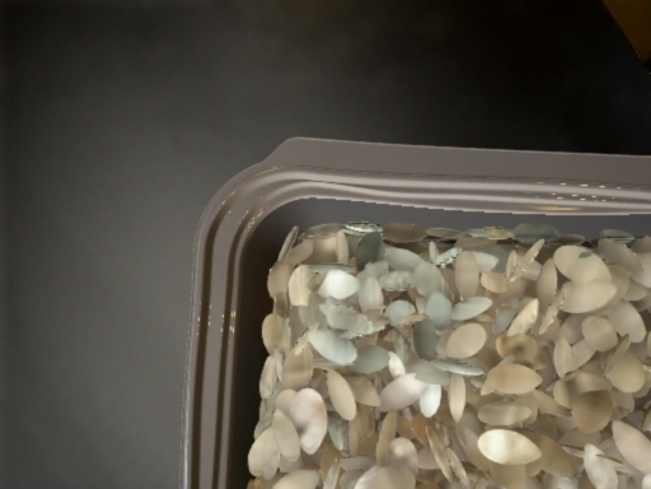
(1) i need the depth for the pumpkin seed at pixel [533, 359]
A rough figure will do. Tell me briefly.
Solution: About 7 inches from the camera.
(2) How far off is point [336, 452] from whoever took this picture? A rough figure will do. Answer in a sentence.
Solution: It's 7 inches away.
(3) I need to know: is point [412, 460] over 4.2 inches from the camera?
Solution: yep
